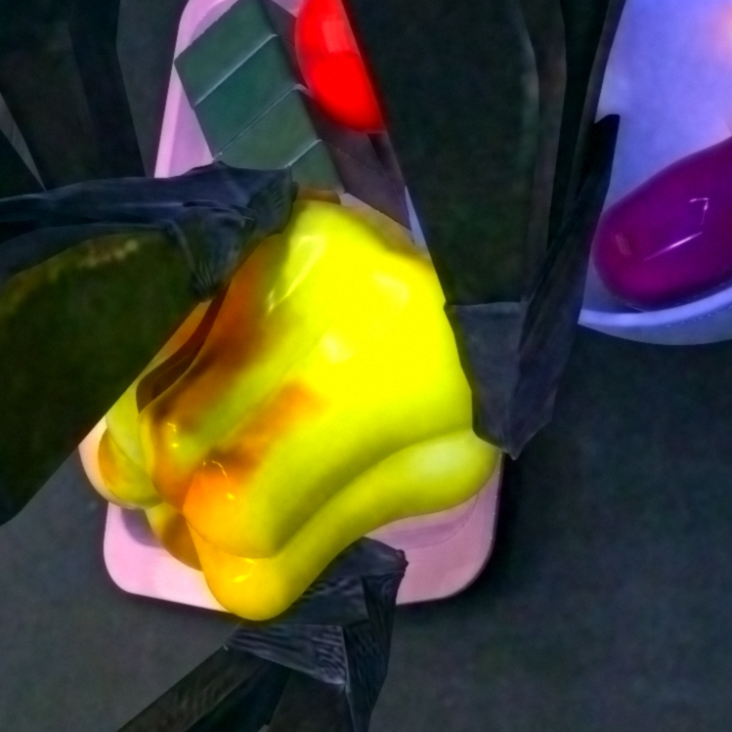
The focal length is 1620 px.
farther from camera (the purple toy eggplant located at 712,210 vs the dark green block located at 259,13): the dark green block
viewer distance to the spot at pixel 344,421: 21.1 cm
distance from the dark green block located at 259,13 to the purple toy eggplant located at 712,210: 17.9 cm
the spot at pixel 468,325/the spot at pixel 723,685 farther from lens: the spot at pixel 723,685
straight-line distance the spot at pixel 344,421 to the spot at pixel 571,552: 23.6 cm
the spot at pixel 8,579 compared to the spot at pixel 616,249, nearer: the spot at pixel 616,249
